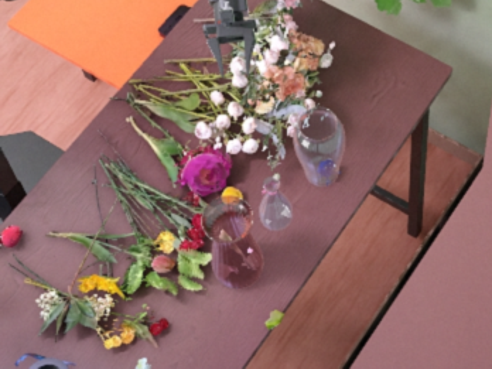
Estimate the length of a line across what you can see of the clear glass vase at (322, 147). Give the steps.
Actual size ≈ 10.1 cm
Edges: (294, 147), (344, 147)
Apparent size = 344 - 294 = 50 px
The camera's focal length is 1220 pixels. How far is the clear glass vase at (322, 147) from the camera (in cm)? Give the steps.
Distance from the camera = focal length * actual size / apparent size = 1220 * 10.1 / 50 = 246.4 cm
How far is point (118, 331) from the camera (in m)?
2.40
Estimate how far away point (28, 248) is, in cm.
250.2
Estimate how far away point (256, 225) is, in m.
2.52
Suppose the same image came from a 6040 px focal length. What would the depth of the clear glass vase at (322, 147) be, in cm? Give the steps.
Distance from the camera = focal length * actual size / apparent size = 6040 * 10.1 / 50 = 1220.1 cm
